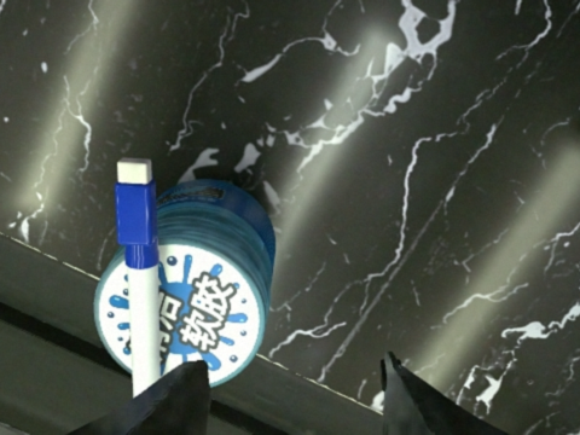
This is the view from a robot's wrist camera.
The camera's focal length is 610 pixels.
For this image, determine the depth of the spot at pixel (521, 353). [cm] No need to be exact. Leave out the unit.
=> 30
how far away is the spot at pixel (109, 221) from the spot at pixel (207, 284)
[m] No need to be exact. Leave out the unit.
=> 0.09
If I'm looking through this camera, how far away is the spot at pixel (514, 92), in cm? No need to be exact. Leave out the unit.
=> 26
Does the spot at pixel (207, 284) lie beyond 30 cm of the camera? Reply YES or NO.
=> NO.
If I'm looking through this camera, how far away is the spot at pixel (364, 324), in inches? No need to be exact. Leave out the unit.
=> 12
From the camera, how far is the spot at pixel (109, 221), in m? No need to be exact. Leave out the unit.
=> 0.29
